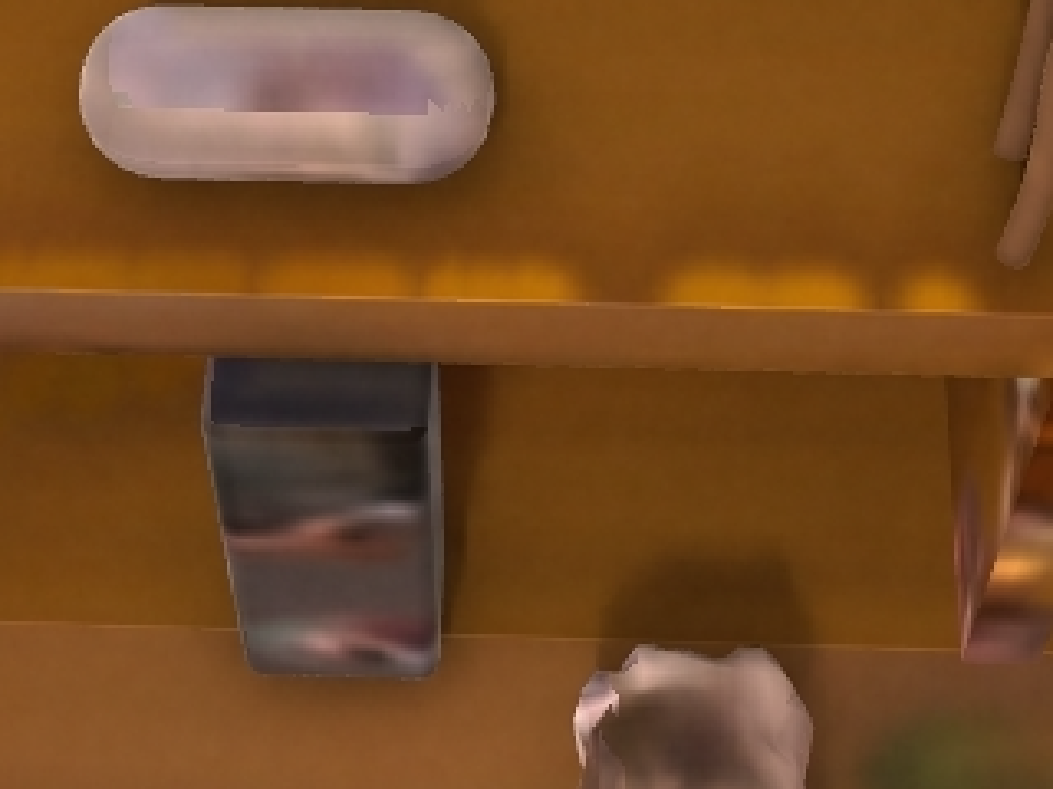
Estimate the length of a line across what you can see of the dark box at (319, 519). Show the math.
Actual size ≈ 4.4 cm
Edges: (220, 519), (443, 519)
Size in pixels = 443 - 220 = 223 px
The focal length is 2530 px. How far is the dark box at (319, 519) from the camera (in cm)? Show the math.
Distance from the camera = focal length * actual size / size in pixels = 2530 * 4.4 / 223 = 49.9 cm
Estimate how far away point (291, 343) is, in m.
0.435
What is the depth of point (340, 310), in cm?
42.6
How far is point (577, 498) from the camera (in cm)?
54.1
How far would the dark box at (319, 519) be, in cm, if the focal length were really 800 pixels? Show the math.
Distance from the camera = focal length * actual size / size in pixels = 800 * 4.4 / 223 = 15.8 cm
